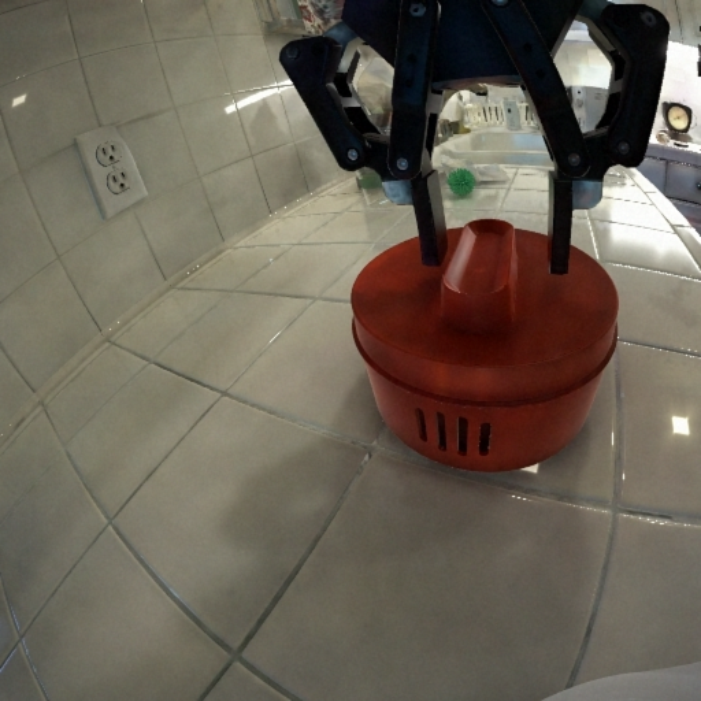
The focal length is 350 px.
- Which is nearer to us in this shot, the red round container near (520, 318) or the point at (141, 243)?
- The red round container near (520, 318).
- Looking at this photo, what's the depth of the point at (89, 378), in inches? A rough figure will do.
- 11 inches.
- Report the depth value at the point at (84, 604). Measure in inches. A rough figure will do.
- 4 inches.
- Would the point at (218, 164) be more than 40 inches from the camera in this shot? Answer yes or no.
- No.
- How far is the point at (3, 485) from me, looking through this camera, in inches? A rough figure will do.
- 7 inches.
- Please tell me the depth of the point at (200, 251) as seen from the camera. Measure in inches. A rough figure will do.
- 17 inches.
